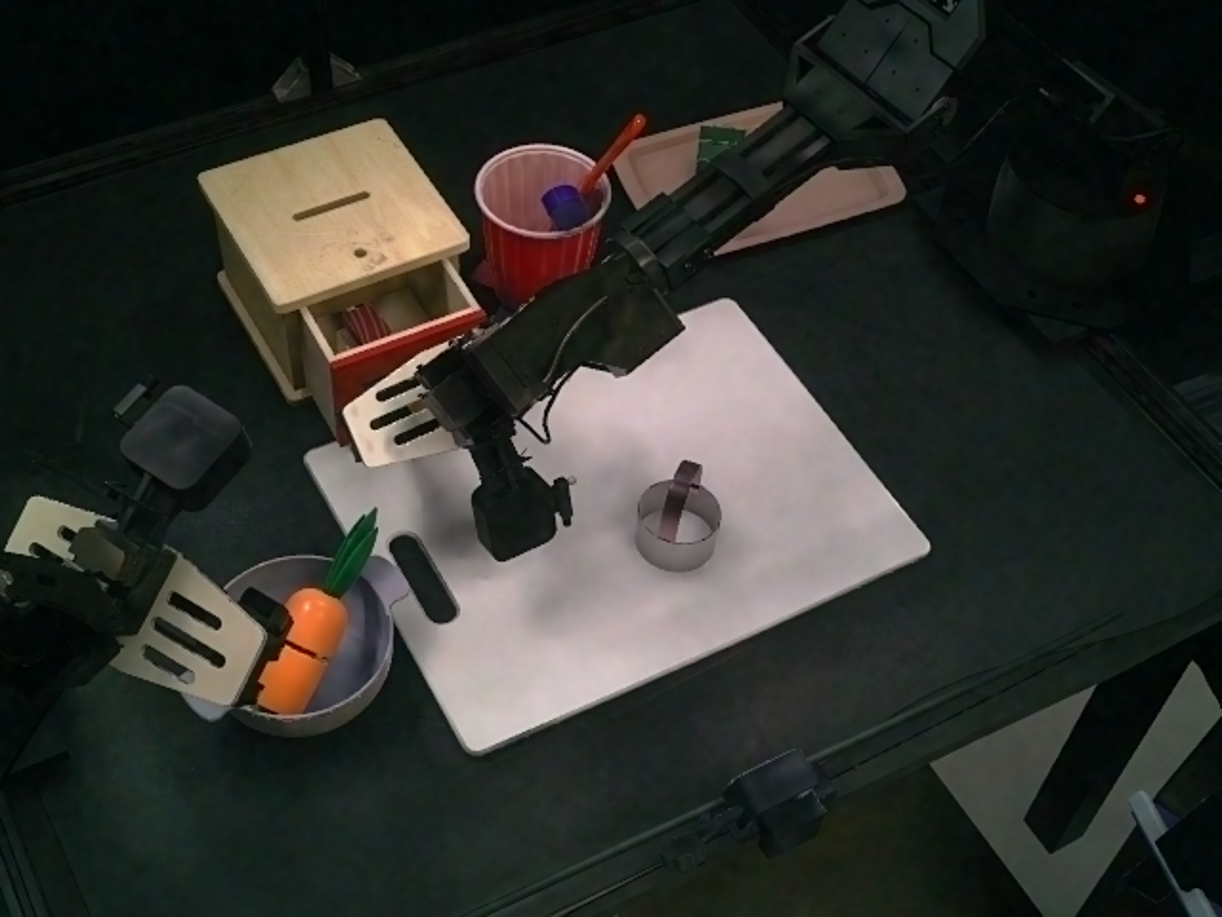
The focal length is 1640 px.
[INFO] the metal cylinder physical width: 58 millimeters.
